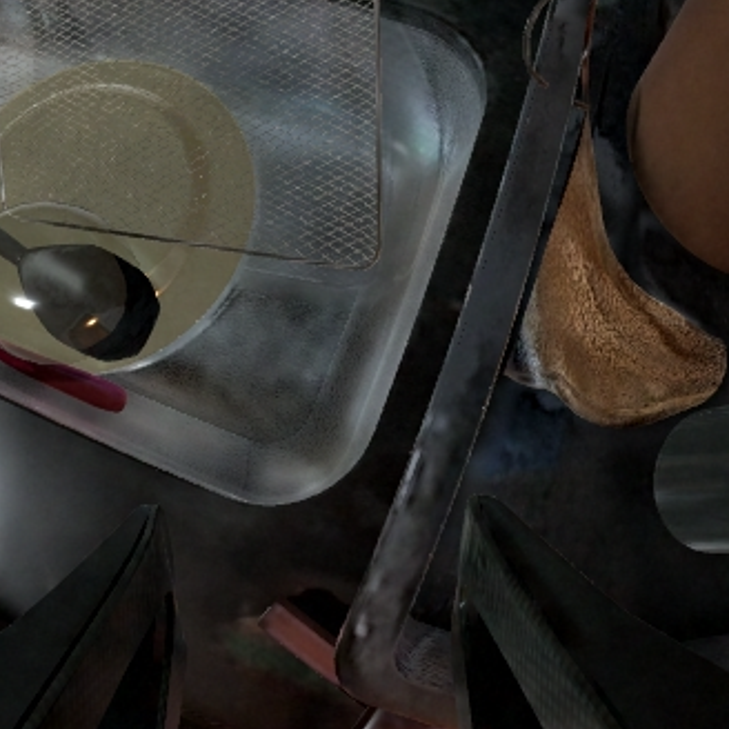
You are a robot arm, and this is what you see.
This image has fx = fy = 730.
In the pointing direction, the distance still to close between the jaws and the red handled utensil located at column 83, row 385 is 29 cm.
The estimated depth of the point at column 370, row 298 from the camera is 45 cm.
The lateral move that lines the hand up with the red handled utensil located at column 83, row 385 is 13 cm left.
The side of the gripper that the point at column 370, row 298 is on is the right.
